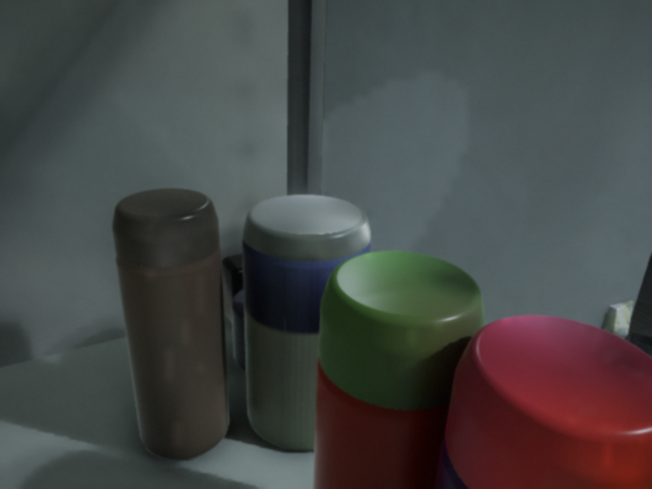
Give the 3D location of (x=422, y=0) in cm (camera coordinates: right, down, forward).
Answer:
(5.8, -14.6, 31.9)

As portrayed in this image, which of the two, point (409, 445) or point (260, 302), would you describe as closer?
point (409, 445)

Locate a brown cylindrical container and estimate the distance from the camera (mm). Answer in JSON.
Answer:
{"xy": [174, 366], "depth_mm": 204}

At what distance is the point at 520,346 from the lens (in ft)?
0.359

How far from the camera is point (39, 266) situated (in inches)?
10.61

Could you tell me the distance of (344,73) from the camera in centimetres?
31.3

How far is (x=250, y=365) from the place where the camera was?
8.96 inches

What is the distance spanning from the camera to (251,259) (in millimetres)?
204

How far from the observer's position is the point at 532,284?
477 millimetres

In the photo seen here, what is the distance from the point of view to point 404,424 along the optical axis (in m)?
0.129

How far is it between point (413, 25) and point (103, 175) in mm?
199

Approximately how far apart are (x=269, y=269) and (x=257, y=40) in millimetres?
144

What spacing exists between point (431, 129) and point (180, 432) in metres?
0.246

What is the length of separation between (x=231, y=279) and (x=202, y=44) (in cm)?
12.6

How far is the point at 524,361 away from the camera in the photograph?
0.105 metres

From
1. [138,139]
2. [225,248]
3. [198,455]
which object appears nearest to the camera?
[198,455]

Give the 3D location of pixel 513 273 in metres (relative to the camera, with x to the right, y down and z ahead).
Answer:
(0.162, 0.025, 0.459)

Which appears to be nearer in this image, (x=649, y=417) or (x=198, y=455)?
(x=649, y=417)
